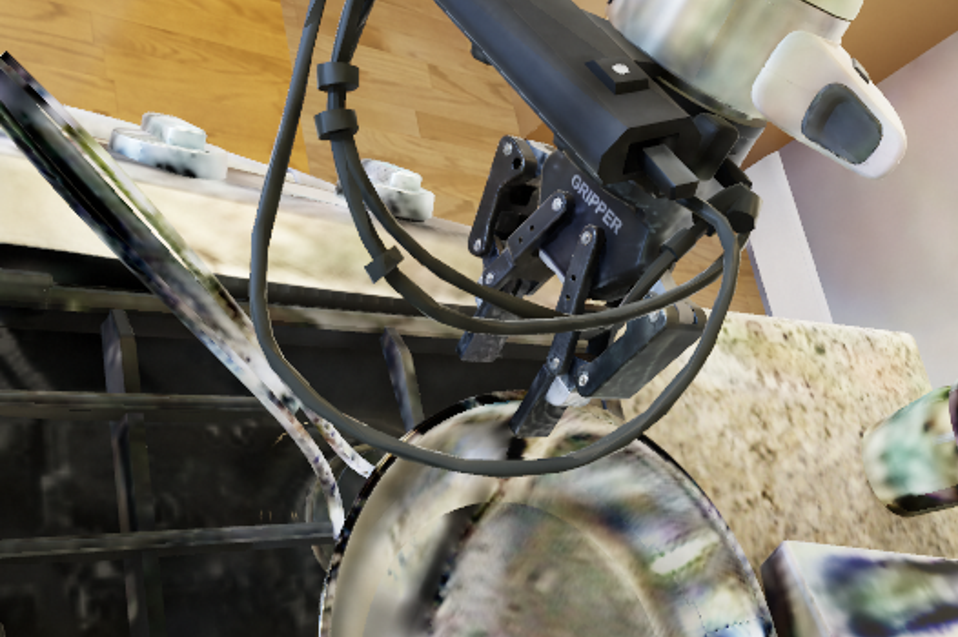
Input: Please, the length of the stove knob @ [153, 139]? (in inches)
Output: About 2.2 inches.
